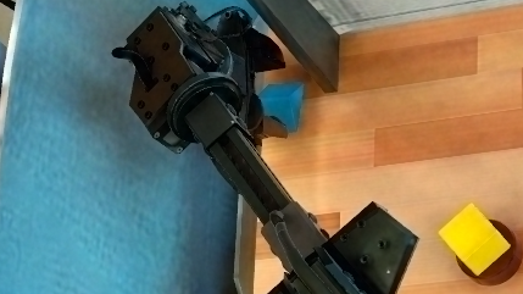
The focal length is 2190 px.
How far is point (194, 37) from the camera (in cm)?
143.1
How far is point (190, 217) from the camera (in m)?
1.608
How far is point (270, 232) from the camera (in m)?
1.262
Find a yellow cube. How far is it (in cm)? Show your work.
Position in the image: (461, 231)
Opposite edges: (454, 217), (493, 261)
Size in pixels = √((493 - 454)² + (261 - 217)²) = 59 px
True size ≈ 3.9 cm
Distance = focal length × true size / size in pixels = 2190 × 3.9 / 59 = 144.8 cm
